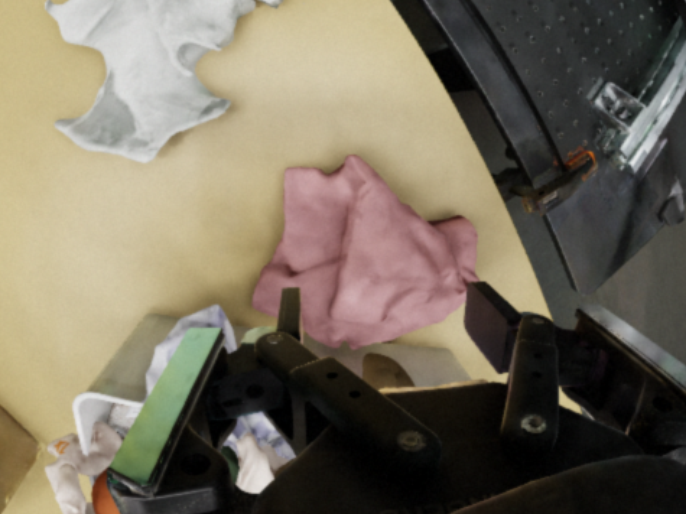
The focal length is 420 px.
Compute the depth of the white towel at (192,16) in camera coordinates. Answer in millimeters.
Answer: 289 millimeters
Compute the depth of the pale printed cloth at (71,498) in camera coordinates. Answer in millimeters.
Answer: 228 millimeters
Compute the depth of the pink cloth at (407,270) in camera coordinates. Answer in millimeters.
Answer: 344 millimeters
Compute the depth of point (317,188) in camera coordinates. Answer in millimeters.
Answer: 378 millimeters
Compute the depth of point (660,371) in camera coordinates. Answer in millimeters.
Answer: 85 millimeters
Compute the depth of point (620,445) in camera coordinates. Answer in millimeters.
Answer: 70 millimeters
